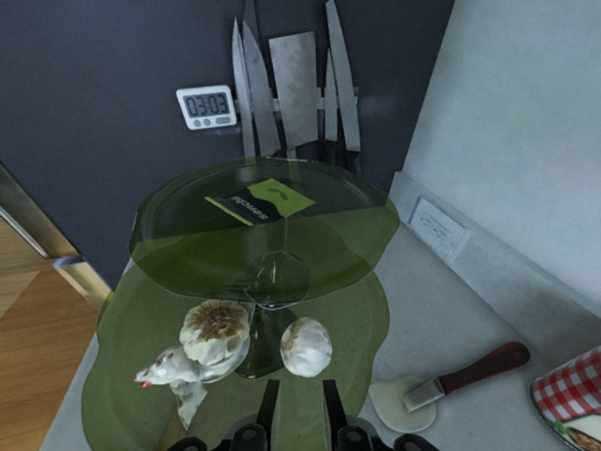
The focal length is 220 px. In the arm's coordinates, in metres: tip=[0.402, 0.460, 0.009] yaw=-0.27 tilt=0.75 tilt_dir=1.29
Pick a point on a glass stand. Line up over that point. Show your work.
Glass stand: at (323, 239)
Where the gripper would land: (300, 427)
Error right in the image ≈ 0.017 m
Error up in the image ≈ 0.086 m
Image right, in the arm's axes = (cos(yaw), sin(yaw)) = (cos(-0.27), sin(-0.27)) = (0.964, -0.267)
Image up, in the arm's axes = (-sin(yaw), cos(yaw)) = (0.267, 0.964)
Move = error right × image right + error up × image up = 0.017 × (0.964, -0.267) + 0.086 × (0.267, 0.964) = (0.039, 0.078) m
Target = tip + move = (0.402, 0.460) + (0.039, 0.078) = (0.441, 0.538) m
Distance to move = √(0.039² + 0.078²) = 0.087 m
Lined up already (within 0.02 m)? 0.087 ≥ 0.02, so no
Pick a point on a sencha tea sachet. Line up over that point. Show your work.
Sencha tea sachet: at (274, 204)
Where the gripper would land: (300, 427)
Error right in the image ≈ -0.023 m
Error up in the image ≈ 0.125 m
Image right, in the arm's axes = (cos(yaw), sin(yaw)) = (cos(-0.27), sin(-0.27)) = (0.964, -0.267)
Image up, in the arm's axes = (-sin(yaw), cos(yaw)) = (0.267, 0.964)
Move = error right × image right + error up × image up = -0.023 × (0.964, -0.267) + 0.125 × (0.267, 0.964) = (0.011, 0.127) m
Target = tip + move = (0.402, 0.460) + (0.011, 0.127) = (0.413, 0.587) m
Distance to move = √(0.011² + 0.127²) = 0.127 m
Lined up already (within 0.02 m)? 0.127 ≥ 0.02, so no
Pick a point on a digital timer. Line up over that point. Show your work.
Digital timer: at (203, 115)
Where the gripper would land: (300, 427)
Error right in the image ≈ -0.162 m
Error up in the image ≈ 0.362 m
Image right, in the arm's axes = (cos(yaw), sin(yaw)) = (cos(-0.27), sin(-0.27)) = (0.964, -0.267)
Image up, in the arm's axes = (-sin(yaw), cos(yaw)) = (0.267, 0.964)
Move = error right × image right + error up × image up = -0.162 × (0.964, -0.267) + 0.362 × (0.267, 0.964) = (-0.060, 0.392) m
Target = tip + move = (0.402, 0.460) + (-0.060, 0.392) = (0.342, 0.852) m
Distance to move = √((-0.060)² + 0.392²) = 0.397 m
Lined up already (within 0.02 m)? 0.397 ≥ 0.02, so no
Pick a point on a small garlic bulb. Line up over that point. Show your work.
Small garlic bulb: at (305, 333)
Where the gripper would land: (300, 427)
Error right in the image ≈ 0.005 m
Error up in the image ≈ 0.051 m
Image right, in the arm's axes = (cos(yaw), sin(yaw)) = (cos(-0.27), sin(-0.27)) = (0.964, -0.267)
Image up, in the arm's axes = (-sin(yaw), cos(yaw)) = (0.267, 0.964)
Move = error right × image right + error up × image up = 0.005 × (0.964, -0.267) + 0.051 × (0.267, 0.964) = (0.018, 0.048) m
Target = tip + move = (0.402, 0.460) + (0.018, 0.048) = (0.420, 0.508) m
Distance to move = √(0.018² + 0.048²) = 0.051 m
Lined up already (within 0.02 m)? 0.051 ≥ 0.02, so no
